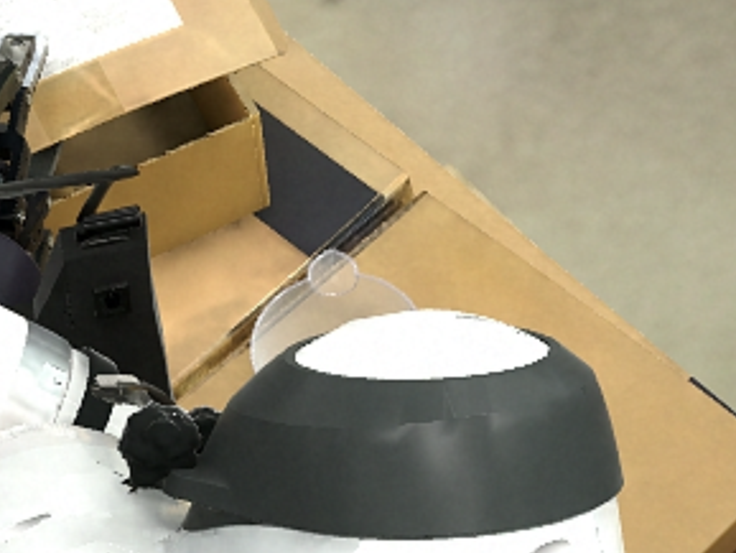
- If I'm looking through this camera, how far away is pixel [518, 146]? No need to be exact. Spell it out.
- nine feet
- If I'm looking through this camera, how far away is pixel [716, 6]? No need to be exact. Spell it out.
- nine feet
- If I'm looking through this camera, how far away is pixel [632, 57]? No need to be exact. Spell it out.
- nine feet
